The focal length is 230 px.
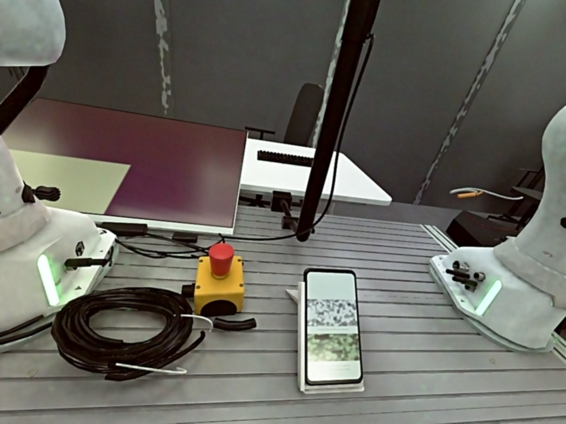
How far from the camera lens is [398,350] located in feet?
1.20

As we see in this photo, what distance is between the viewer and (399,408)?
0.972 feet

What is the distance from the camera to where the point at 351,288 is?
338mm

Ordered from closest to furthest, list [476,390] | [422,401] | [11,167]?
[11,167], [422,401], [476,390]

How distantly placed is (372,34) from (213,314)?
0.42 meters

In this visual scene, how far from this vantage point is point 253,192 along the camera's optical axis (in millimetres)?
944

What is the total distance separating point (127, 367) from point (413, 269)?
566 mm

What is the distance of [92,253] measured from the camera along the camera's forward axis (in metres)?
0.39

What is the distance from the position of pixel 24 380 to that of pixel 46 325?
0.183ft

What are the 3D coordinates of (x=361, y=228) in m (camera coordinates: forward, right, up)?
(0.667, 0.228, -0.049)

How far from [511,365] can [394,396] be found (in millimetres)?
235

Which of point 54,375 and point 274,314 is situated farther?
point 274,314

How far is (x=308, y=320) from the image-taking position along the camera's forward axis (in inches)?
12.32

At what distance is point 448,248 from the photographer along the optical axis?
664 millimetres

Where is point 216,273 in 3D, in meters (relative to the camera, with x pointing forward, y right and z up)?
(0.344, -0.099, -0.091)

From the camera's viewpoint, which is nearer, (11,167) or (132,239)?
(11,167)

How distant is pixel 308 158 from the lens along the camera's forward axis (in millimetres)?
1262
